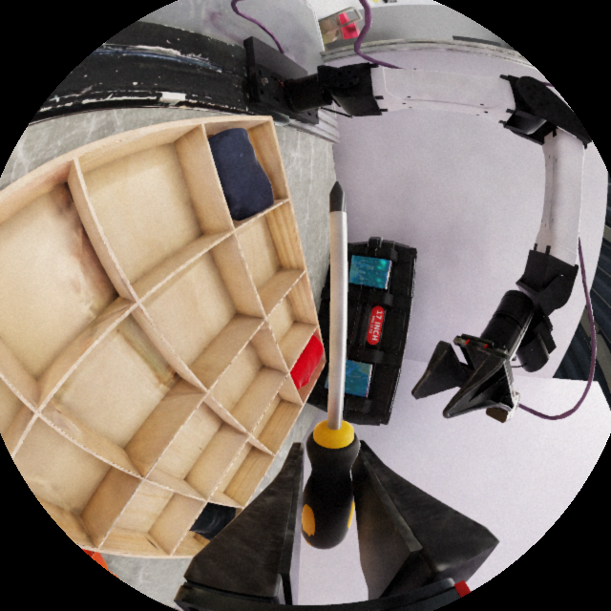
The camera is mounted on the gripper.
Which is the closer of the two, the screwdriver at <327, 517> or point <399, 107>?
the screwdriver at <327, 517>
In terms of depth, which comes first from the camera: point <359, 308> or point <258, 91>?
point <258, 91>
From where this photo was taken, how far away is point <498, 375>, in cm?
16.9 centimetres
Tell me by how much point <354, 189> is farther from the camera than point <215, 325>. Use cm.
33.4 centimetres
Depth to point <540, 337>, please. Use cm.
19.4 centimetres
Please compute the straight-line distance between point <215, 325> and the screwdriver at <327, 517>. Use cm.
22.7 centimetres
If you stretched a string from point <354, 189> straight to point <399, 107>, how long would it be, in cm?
37.2 centimetres
